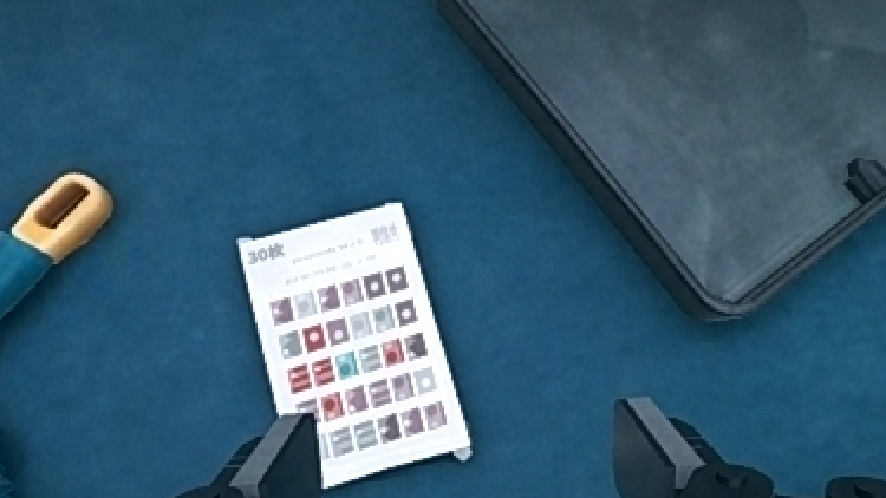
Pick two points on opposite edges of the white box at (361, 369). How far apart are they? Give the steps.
Physical span: about 14.2 cm
Edge pixels: (326, 222), (385, 467)
Span in pixels = sqrt((385 - 326)^2 + (467 - 222)^2) = 252 px
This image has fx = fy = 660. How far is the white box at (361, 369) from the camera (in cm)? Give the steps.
Depth = focal length * physical span / span in pixels = 660 * 14.2 / 252 = 37.2 cm
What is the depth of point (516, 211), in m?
0.396
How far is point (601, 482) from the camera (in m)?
0.369
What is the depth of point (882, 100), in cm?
40.6
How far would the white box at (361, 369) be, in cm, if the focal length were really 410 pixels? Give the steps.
Depth = focal length * physical span / span in pixels = 410 * 14.2 / 252 = 23.1 cm
